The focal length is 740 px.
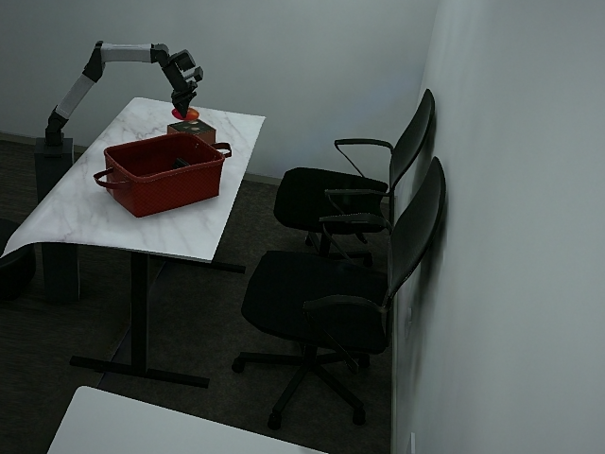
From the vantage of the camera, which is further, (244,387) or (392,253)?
(244,387)

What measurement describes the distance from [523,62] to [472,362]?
678 millimetres

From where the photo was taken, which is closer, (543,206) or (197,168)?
(543,206)

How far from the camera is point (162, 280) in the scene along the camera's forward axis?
3.46 meters

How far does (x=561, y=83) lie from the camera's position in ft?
4.29

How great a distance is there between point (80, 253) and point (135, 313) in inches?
37.85

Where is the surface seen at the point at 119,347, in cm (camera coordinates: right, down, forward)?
(-75.5, 49.7, 303.8)

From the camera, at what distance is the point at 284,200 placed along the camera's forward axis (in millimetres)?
3343

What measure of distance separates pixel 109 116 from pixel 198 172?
1948 millimetres

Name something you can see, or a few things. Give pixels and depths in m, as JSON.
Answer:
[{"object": "red storage basket", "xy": [163, 188], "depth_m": 2.525}, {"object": "chair", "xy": [292, 295], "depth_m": 2.726}]

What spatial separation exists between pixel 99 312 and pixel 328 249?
1097 mm

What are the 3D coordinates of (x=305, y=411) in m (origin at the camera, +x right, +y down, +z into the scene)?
(0.013, 0.716, 2.853)

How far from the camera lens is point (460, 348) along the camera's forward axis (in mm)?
1808

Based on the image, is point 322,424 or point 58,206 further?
point 322,424

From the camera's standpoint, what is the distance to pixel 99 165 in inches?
111.11

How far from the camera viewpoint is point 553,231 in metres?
1.21

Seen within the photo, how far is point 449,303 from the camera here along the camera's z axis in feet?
6.77

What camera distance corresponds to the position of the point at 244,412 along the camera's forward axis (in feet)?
9.22
